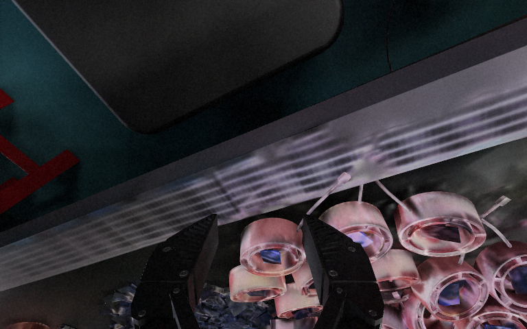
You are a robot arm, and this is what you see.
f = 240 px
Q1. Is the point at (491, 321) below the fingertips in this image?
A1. Yes.

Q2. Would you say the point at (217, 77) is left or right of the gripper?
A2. Left.

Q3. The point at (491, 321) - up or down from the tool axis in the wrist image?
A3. Down.

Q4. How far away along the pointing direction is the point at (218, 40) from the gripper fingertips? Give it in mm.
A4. 360 mm.

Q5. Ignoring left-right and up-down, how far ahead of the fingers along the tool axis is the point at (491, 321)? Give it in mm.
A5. 18 mm.

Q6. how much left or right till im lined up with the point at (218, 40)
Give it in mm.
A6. 90 mm left.

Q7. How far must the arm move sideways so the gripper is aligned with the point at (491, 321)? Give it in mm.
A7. 238 mm right.

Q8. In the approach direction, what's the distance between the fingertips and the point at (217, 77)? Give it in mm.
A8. 387 mm.

